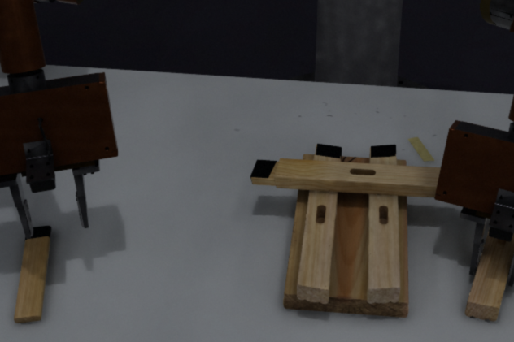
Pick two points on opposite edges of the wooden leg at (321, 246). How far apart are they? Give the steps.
Real size ≈ 3.4 cm
Opposite edges: (302, 245), (333, 248)
Size in pixels = sqrt((333 - 302)^2 + (248 - 245)^2) = 31 px
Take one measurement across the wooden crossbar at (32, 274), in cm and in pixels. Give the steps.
Real size ≈ 3.0 cm
Opposite edges: (20, 273), (46, 276)
Size in pixels = sqrt((46 - 20)^2 + (276 - 273)^2) = 26 px
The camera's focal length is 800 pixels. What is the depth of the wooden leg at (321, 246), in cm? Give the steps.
Depth = focal length * real size / size in pixels = 800 * 3.4 / 31 = 87.7 cm
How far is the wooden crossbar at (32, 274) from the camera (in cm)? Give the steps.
Depth = focal length * real size / size in pixels = 800 * 3.0 / 26 = 92.3 cm
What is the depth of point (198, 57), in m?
2.624
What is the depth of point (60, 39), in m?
2.713
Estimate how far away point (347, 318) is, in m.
0.861
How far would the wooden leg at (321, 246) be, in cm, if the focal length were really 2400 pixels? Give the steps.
Depth = focal length * real size / size in pixels = 2400 * 3.4 / 31 = 263.2 cm
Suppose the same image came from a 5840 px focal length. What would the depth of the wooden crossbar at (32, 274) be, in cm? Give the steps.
Depth = focal length * real size / size in pixels = 5840 * 3.0 / 26 = 673.8 cm
